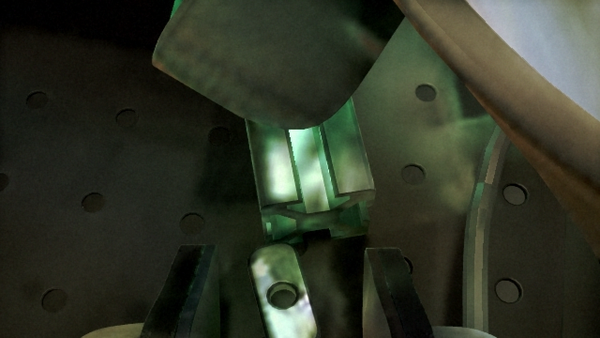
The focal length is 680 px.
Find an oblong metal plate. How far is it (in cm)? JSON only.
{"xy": [284, 260], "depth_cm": 15.5}
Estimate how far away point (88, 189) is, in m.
0.170
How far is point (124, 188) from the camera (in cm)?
17.0
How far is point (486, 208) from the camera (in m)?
0.133
